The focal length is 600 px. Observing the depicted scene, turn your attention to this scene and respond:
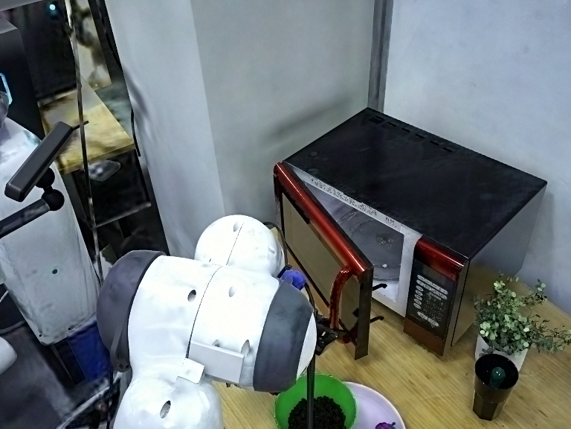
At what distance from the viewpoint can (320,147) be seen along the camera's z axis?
4.575 feet

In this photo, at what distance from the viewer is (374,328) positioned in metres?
1.355

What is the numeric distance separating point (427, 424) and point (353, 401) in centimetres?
16.0

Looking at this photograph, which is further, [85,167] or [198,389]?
[85,167]

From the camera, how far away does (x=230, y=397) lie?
124.8 centimetres

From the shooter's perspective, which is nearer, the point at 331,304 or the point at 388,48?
the point at 331,304

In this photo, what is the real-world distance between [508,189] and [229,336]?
35.03 inches

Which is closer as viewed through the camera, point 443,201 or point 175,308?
point 175,308

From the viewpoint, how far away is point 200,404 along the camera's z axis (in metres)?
0.525

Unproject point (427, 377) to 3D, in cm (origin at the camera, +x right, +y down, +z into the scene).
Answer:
(29.7, 34.0, 125.1)

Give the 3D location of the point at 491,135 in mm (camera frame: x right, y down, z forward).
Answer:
(475, -181, 1375)

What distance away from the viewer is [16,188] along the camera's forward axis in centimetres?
88.7

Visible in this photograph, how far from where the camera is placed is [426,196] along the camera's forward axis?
4.070 feet

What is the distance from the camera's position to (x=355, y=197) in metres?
1.248

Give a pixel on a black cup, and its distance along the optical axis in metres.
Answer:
[488, 408], 1.136 metres

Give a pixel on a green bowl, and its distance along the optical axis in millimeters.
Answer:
(346, 400), 1174 millimeters

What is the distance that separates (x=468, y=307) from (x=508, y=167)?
1.070 ft

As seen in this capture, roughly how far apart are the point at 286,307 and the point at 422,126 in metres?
1.098

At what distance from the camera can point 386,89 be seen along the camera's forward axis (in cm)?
159.8

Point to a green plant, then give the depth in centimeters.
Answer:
[510, 343], 115.6 centimeters
